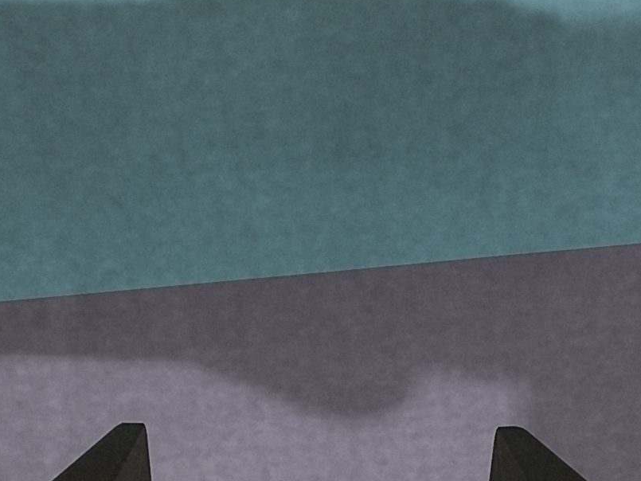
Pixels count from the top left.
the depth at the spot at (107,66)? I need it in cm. 16.9
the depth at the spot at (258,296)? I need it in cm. 19.4
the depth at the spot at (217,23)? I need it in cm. 16.6
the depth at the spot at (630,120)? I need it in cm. 17.7
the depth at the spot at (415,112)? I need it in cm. 17.5
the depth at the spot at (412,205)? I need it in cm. 18.5
